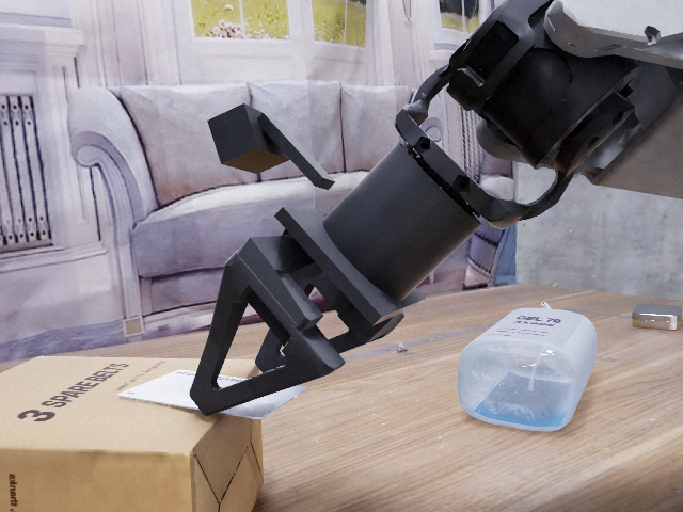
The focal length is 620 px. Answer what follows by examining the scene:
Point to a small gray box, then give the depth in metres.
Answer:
[648,315], 0.884 metres

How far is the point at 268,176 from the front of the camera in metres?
0.957

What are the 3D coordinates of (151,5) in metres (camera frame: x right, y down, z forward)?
(-0.263, -0.346, 0.859)

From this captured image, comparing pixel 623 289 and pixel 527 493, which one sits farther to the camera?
pixel 623 289

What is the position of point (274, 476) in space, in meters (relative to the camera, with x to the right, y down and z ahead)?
(-0.046, 0.153, 0.432)

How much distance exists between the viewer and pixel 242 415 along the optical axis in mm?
298

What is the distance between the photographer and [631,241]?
3.978 ft

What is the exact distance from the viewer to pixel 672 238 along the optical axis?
1.150 m

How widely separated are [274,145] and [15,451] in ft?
0.618

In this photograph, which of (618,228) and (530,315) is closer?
(530,315)

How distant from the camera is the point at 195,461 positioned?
26.5 cm

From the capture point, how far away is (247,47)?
36.50 inches

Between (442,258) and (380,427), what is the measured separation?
267mm

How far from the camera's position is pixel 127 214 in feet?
2.768

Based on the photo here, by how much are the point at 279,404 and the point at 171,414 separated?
53 millimetres

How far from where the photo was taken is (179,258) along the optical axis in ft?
2.950

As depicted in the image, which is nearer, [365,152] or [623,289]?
[365,152]

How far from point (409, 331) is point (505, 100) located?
2.152 ft
